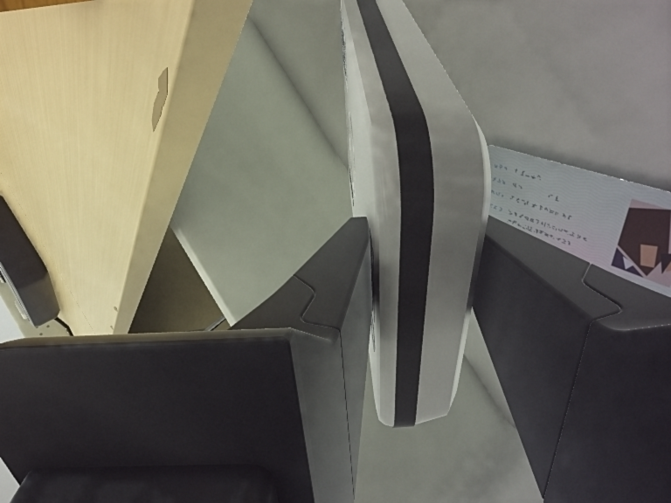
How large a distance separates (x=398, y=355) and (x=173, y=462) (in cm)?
6.3

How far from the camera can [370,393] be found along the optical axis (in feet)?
0.811

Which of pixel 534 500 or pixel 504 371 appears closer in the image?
pixel 504 371

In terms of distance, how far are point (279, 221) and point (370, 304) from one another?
0.543ft

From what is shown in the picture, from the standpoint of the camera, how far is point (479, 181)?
77mm

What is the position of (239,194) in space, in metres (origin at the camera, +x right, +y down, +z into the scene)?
(-0.051, -0.030, 0.253)

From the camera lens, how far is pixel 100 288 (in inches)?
13.30

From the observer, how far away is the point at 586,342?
59mm

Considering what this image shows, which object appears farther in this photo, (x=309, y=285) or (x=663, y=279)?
(x=663, y=279)

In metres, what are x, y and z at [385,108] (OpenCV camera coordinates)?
(0.009, -0.024, 0.081)

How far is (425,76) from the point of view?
9.3 cm

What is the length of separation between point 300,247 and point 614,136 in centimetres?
15.3

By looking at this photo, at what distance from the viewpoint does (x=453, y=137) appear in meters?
0.076

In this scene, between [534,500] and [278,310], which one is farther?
[534,500]

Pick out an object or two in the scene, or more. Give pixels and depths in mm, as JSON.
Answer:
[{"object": "flat white box", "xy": [407, 111], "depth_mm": 79}]

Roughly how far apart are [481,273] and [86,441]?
7.3 cm

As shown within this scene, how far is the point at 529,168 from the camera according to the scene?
19.6 centimetres

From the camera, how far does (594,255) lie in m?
0.192
